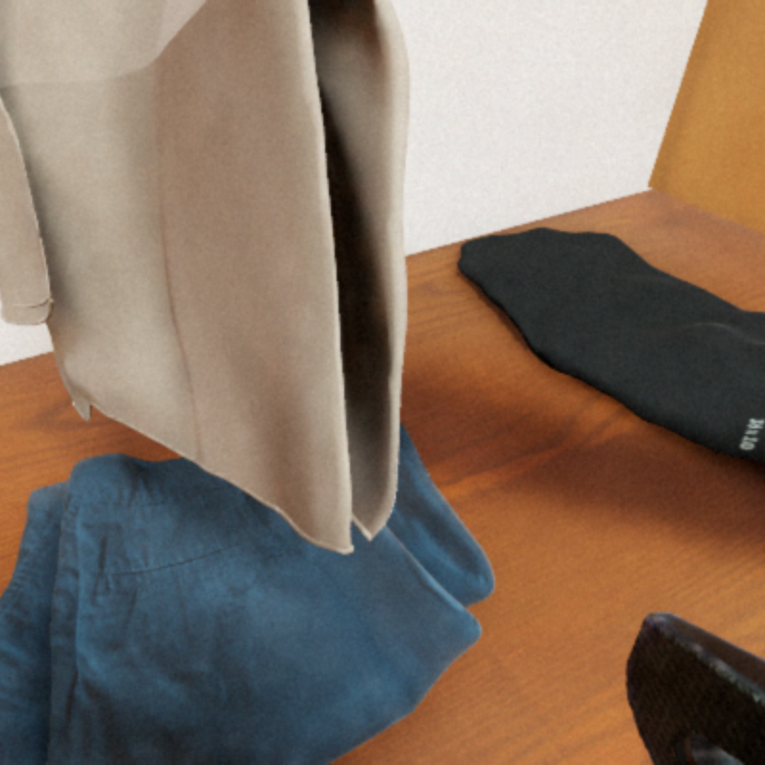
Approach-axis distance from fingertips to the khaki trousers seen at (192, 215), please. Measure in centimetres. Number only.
13.1
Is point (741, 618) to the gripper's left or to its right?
right
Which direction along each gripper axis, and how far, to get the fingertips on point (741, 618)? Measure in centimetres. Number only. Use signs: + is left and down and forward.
(-28.1, 23.2, 26.3)
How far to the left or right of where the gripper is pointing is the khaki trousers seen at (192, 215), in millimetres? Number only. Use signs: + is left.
32
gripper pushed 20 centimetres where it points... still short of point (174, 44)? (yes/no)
no
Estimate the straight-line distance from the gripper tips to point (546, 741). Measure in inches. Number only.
13.6
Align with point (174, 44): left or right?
left
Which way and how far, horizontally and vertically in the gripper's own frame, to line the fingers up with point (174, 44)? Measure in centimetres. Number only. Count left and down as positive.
(3.3, -8.6)
